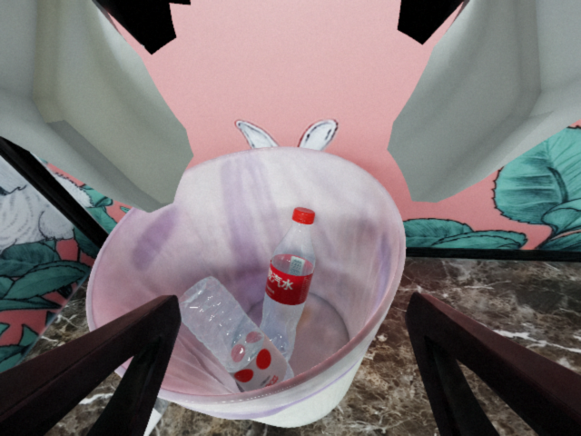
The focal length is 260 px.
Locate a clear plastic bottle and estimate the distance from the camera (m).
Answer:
[298,252], 0.331 m

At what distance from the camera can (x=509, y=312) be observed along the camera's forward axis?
16.69 inches

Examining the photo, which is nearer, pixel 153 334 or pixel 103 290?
pixel 153 334

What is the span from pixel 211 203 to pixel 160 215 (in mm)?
65

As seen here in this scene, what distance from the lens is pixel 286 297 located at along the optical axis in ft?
1.121

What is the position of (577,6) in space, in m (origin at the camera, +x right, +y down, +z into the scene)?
(0.016, -0.011, 0.014)

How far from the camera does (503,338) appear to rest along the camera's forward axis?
6.6 cm

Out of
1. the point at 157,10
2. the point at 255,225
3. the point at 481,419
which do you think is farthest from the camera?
the point at 255,225

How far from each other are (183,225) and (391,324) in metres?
0.369

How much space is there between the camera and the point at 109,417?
0.248ft

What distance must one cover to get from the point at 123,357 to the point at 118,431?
0.93 inches

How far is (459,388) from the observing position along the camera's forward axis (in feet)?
0.264

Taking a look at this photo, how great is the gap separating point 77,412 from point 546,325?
0.753 meters

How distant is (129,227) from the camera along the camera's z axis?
0.835 feet

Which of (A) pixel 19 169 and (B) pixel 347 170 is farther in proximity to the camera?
(A) pixel 19 169

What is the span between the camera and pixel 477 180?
1.5 centimetres

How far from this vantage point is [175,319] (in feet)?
0.332

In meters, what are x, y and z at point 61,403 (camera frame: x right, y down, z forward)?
(-0.046, 0.037, 0.051)
